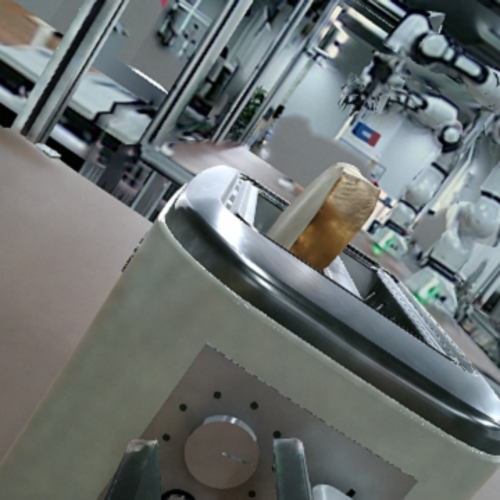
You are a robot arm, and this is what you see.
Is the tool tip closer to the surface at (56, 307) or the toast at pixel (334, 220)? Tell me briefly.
That would be the toast at pixel (334, 220).

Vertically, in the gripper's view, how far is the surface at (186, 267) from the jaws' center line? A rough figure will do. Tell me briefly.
2 inches up.

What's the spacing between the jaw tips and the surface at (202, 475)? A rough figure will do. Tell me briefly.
Close to 1 inch.

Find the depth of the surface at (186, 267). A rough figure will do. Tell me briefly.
It's about 7 inches away.

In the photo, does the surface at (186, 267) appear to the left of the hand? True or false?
True.

